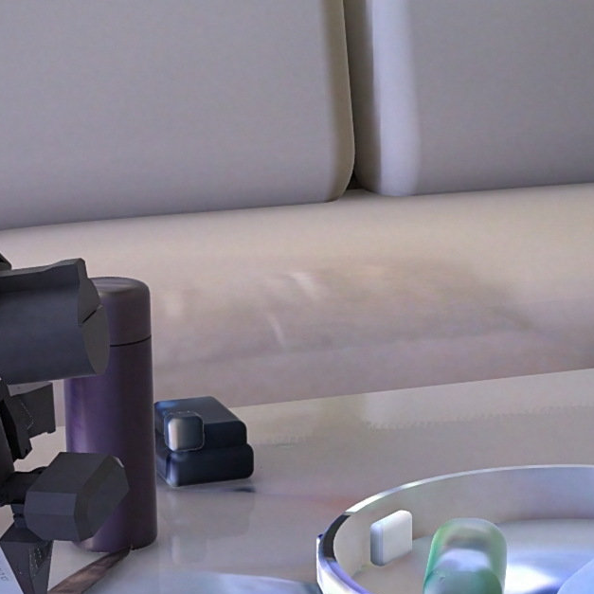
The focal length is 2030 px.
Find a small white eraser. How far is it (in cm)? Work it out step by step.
Location: (391, 543)
Endpoints: (391, 514), (391, 561)
Apparent size = 561 - 514 = 47 px
Actual size: about 2.9 cm
Depth = focal length * actual size / apparent size = 2030 * 2.9 / 47 = 125.3 cm
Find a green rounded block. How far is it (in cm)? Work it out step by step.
Location: (464, 563)
Endpoints: (427, 565), (505, 578)
Apparent size = sqrt((505 - 427)^2 + (578 - 565)^2) = 79 px
Actual size: about 4.4 cm
Depth = focal length * actual size / apparent size = 2030 * 4.4 / 79 = 113.1 cm
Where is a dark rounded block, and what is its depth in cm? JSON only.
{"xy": [196, 445], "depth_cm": 157.2}
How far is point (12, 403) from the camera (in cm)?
122.4
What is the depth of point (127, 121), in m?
2.88
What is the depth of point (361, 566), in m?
1.24
